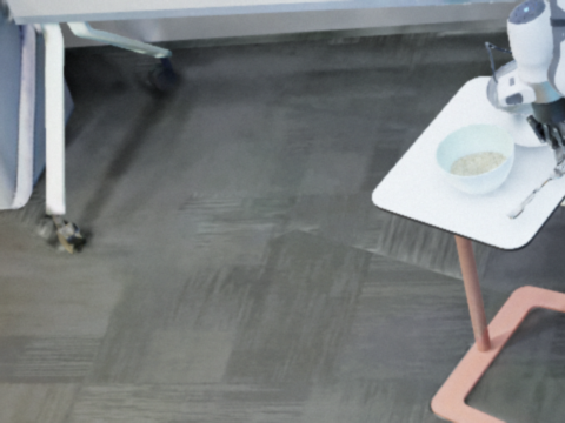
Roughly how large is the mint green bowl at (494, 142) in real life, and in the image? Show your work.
Actual size ≈ 15.0 cm
Edges: (434, 159), (512, 159)
Apparent size = 512 - 434 = 78 px
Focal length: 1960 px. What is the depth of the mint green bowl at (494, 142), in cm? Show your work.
Distance from the camera = focal length · actual size / apparent size = 1960 · 15.0 / 78 = 376.9 cm
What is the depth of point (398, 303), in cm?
441.0
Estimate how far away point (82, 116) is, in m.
5.226
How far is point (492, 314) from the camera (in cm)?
431.4
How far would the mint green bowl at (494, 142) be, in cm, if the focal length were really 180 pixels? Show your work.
Distance from the camera = focal length · actual size / apparent size = 180 · 15.0 / 78 = 34.6 cm
